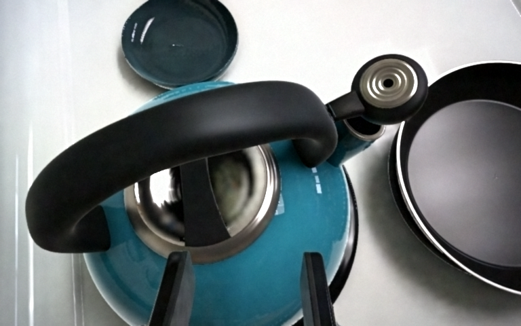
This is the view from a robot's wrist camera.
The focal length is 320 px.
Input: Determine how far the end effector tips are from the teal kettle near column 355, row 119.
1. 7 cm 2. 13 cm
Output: 2
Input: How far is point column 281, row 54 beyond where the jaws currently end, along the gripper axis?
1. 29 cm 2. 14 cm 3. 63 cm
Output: 1
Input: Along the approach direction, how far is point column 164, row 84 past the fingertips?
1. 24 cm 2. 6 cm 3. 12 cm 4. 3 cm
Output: 1
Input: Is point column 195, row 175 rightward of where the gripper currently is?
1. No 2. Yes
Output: 1
